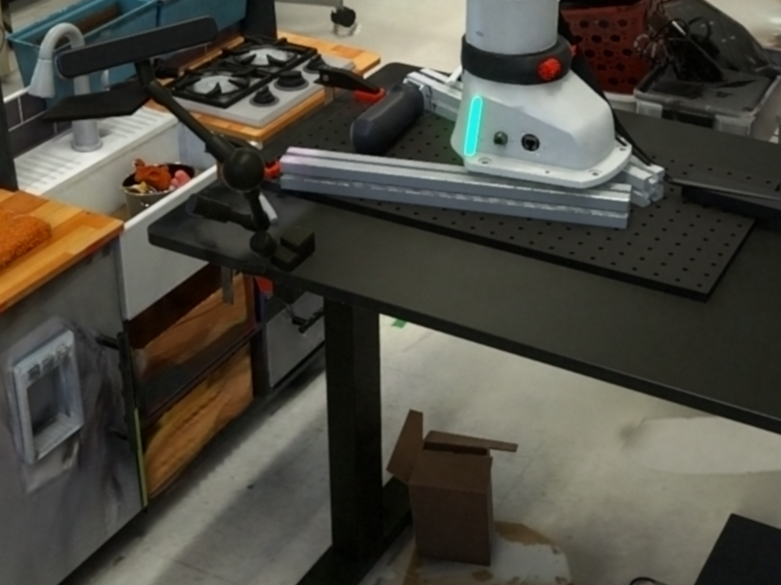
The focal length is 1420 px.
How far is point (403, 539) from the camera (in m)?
2.270
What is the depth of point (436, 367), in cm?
269.5
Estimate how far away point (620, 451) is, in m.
2.470
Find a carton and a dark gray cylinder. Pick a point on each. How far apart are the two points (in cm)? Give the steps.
Carton: pixel (461, 524), depth ≈ 214.7 cm
Dark gray cylinder: pixel (365, 129), depth ≈ 183.5 cm
Offset across the image ≈ 60.9 cm
Depth offset = 214.7 - 183.5 = 31.2 cm
Distance = √(offset across the image² + depth offset²) = √(60.9² + 31.2²) = 68.4 cm
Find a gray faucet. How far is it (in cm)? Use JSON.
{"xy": [39, 84], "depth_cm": 208.9}
